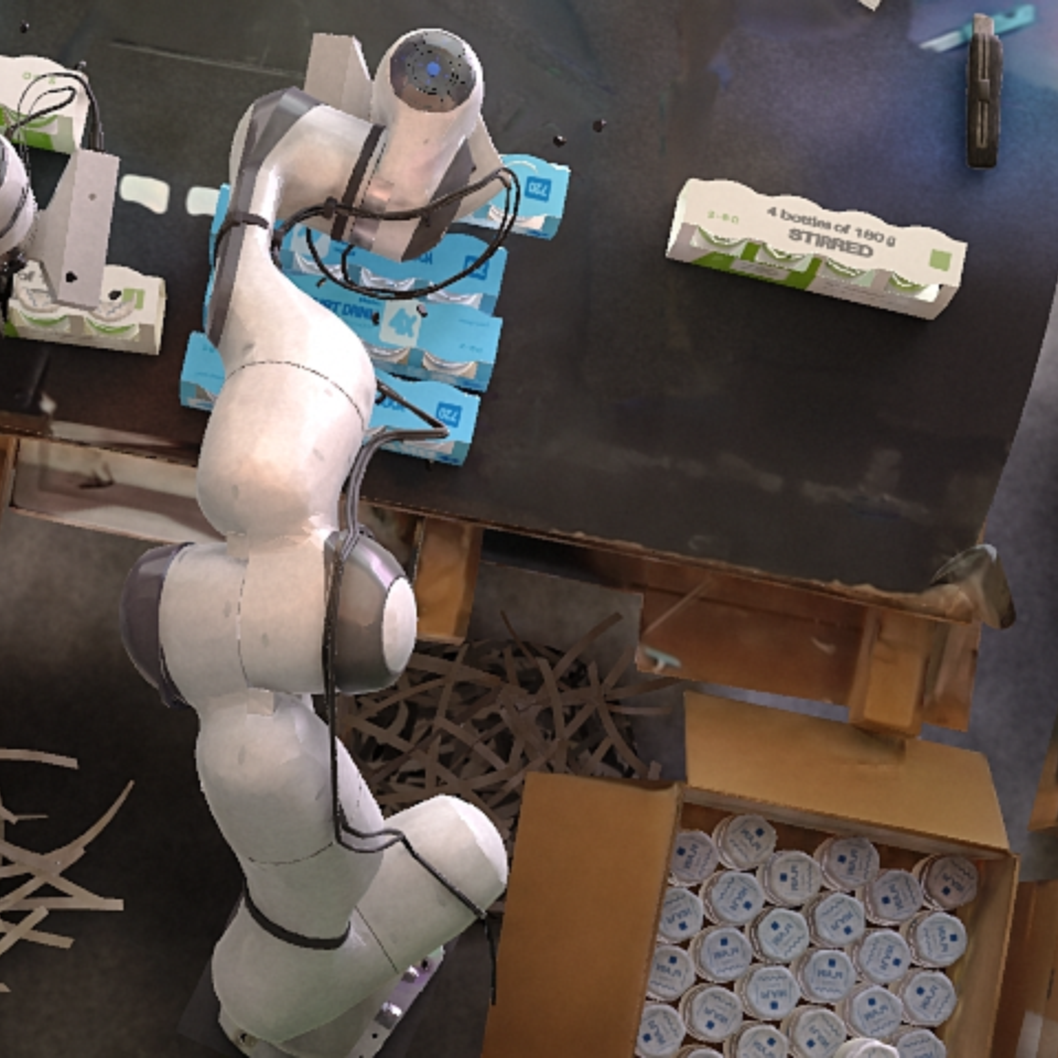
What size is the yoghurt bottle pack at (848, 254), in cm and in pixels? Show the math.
Actual span ~ 27.8 cm
Opposite edges: (674, 213), (960, 281)
Span in pixels = sqrt((960 - 674)**2 + (281 - 213)**2) = 294 px
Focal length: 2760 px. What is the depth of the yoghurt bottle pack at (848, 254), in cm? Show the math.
Distance = focal length * actual span / span in pixels = 2760 * 27.8 / 294 = 261.0 cm
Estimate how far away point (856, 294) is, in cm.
266.6
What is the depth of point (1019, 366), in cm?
270.6
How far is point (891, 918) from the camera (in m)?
2.719
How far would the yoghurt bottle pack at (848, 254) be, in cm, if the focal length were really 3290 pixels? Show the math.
Distance = focal length * actual span / span in pixels = 3290 * 27.8 / 294 = 311.1 cm
